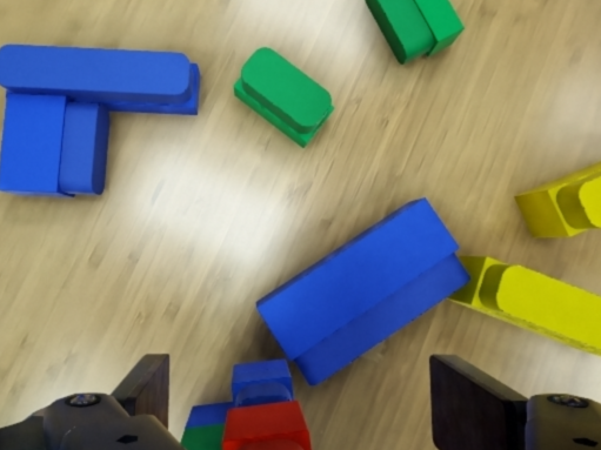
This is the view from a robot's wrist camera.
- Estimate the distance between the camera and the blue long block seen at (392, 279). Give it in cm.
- 30.1 cm
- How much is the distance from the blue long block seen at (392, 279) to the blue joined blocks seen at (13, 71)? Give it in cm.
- 27.0 cm
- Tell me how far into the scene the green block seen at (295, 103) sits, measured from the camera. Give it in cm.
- 29.2 cm
